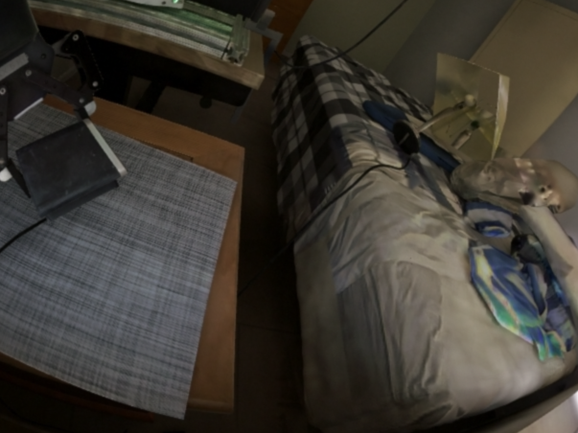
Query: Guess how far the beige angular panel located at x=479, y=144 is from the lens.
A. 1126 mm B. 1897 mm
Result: A
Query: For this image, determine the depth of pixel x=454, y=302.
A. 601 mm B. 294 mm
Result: A
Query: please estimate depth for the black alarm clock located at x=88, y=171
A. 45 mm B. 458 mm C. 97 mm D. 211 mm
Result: D
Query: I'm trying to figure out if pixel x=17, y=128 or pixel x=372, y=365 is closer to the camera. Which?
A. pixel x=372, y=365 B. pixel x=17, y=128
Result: B
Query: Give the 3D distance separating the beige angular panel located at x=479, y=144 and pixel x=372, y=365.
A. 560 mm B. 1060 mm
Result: B
